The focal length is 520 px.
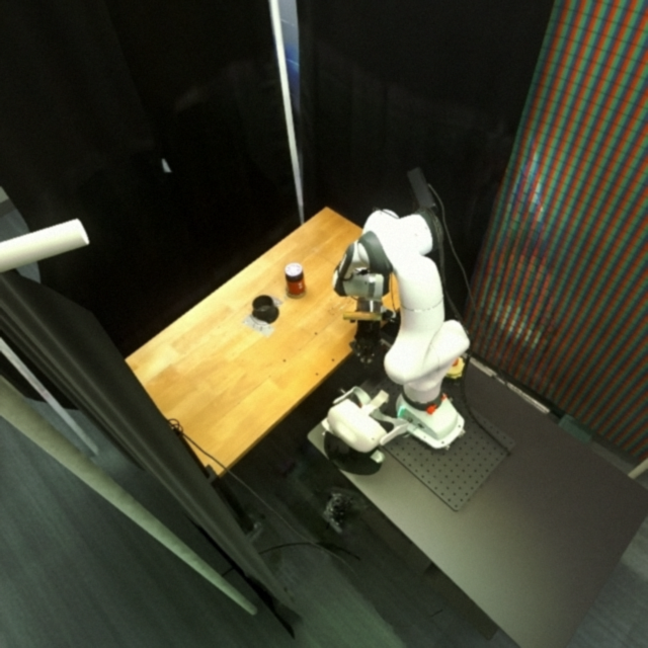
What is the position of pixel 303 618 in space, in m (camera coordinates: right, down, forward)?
(-0.085, 1.207, 2.150)

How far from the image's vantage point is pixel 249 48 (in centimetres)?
185.2

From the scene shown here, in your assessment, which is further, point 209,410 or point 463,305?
point 463,305

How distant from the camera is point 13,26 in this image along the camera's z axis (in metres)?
1.300

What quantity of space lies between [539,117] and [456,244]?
61.6 centimetres

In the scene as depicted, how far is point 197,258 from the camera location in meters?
2.211

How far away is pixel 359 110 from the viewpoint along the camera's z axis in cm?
192.7

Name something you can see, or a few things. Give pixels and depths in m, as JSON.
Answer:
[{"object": "white vr headset", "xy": [360, 432], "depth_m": 1.478}, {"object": "black holder", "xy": [257, 307], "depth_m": 2.009}]

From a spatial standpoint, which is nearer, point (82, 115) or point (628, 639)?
point (82, 115)

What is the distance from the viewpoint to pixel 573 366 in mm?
2225

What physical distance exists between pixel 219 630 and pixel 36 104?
2.023 m

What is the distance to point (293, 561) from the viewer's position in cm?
229.0

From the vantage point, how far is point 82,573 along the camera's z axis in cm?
230.7

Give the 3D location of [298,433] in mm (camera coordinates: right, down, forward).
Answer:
(-130, 553, 2637)

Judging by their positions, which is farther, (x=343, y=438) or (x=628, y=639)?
(x=628, y=639)

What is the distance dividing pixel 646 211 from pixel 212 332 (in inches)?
58.64

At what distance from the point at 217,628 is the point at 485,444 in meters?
1.380

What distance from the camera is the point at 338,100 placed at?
6.523 feet
